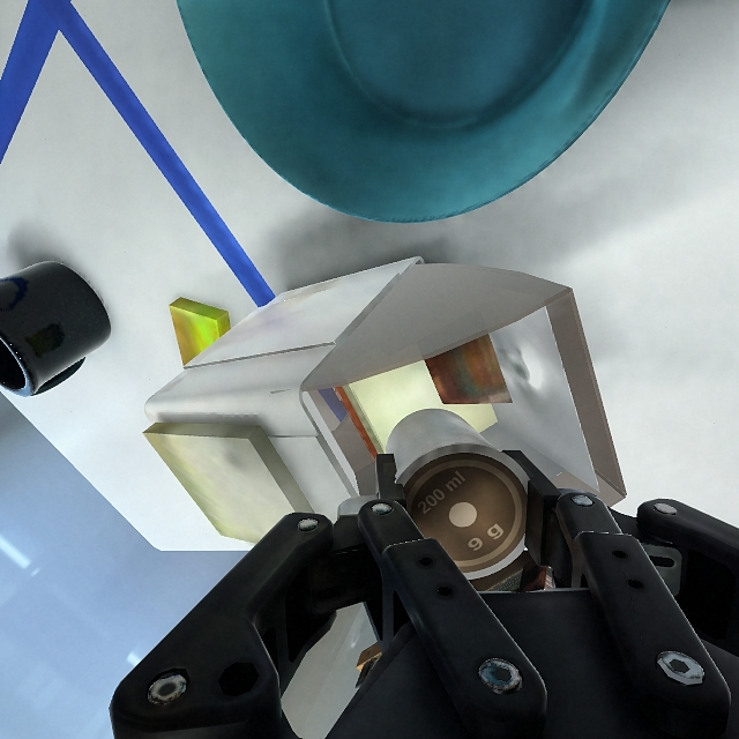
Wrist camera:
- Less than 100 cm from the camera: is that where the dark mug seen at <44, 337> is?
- Yes.
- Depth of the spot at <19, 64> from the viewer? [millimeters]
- Approx. 333 mm.
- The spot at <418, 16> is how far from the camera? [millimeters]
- Approx. 211 mm.
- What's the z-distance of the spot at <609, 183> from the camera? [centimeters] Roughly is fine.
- Approx. 22 cm.
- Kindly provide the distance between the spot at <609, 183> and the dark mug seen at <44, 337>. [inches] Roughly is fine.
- Approx. 18 in.
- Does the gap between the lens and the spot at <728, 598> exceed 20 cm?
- No.
